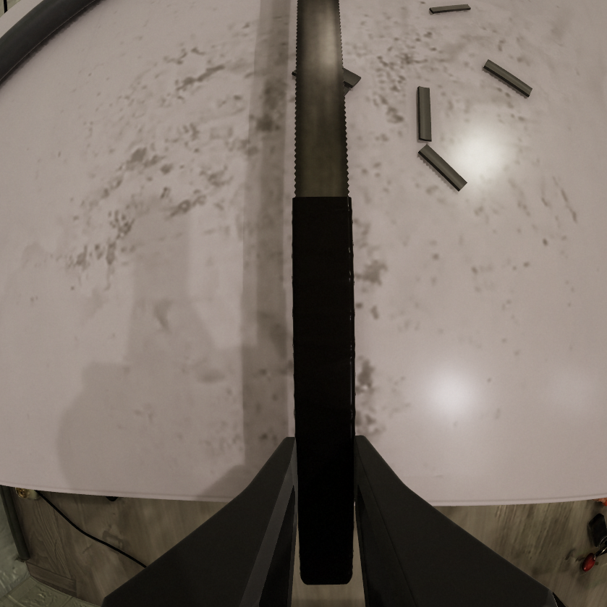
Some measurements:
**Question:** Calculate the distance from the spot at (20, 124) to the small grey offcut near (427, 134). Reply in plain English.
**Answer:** Somewhere around 0.241 m.

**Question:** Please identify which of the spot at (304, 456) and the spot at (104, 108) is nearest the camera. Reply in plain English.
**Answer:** Closer: the spot at (304, 456)

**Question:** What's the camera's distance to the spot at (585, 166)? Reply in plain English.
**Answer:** About 0.150 m from the camera.

